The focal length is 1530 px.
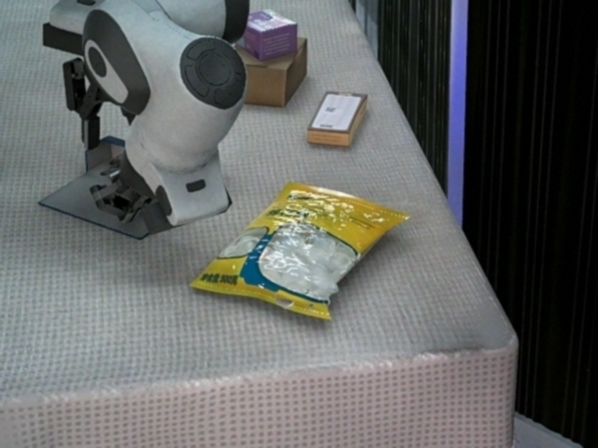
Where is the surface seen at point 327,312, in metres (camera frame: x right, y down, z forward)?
(0.029, 0.090, 1.552)

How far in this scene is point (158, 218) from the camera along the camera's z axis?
1.56m

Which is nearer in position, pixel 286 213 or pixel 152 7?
pixel 152 7

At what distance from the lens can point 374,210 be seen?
5.639ft

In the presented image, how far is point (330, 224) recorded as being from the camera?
5.483ft

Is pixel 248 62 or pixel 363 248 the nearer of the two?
pixel 363 248

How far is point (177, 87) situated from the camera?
144.0 cm

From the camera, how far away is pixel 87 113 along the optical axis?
179.9 cm

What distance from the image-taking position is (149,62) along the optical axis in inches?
57.63

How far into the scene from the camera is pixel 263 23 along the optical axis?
6.617ft

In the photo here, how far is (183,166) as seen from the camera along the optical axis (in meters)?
1.54

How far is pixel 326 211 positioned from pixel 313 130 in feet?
0.78

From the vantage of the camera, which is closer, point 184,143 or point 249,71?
point 184,143

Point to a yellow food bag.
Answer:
(291, 259)

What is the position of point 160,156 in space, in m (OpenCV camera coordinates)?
(-0.139, -0.068, 1.530)

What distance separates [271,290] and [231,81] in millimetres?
246

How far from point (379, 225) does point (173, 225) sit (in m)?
0.25

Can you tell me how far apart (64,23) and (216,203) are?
0.28 metres
